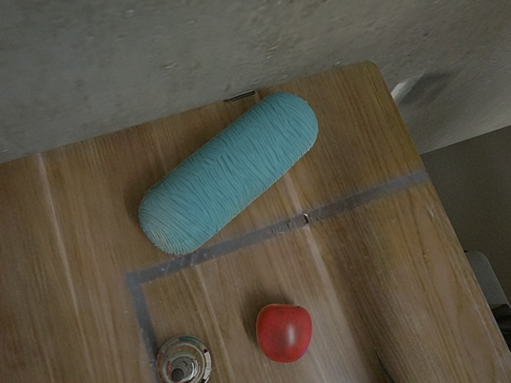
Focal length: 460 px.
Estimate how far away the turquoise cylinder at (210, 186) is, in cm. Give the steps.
True size: about 28.2 cm
Edge pixels: (148, 238), (309, 106)
Size in pixels = sqrt((309 - 148)^2 + (238 - 106)^2) = 208 px
Depth = focal length * true size / size in pixels = 460 * 28.2 / 208 = 62.4 cm
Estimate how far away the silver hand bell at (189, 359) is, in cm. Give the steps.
True size: about 7.5 cm
Edge pixels: (156, 359), (212, 359)
Size in pixels = 212 - 156 = 56 px
Depth = focal length * true size / size in pixels = 460 * 7.5 / 56 = 61.6 cm
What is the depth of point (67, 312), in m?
0.63
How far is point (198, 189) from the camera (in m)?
0.59
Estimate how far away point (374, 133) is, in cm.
74.7
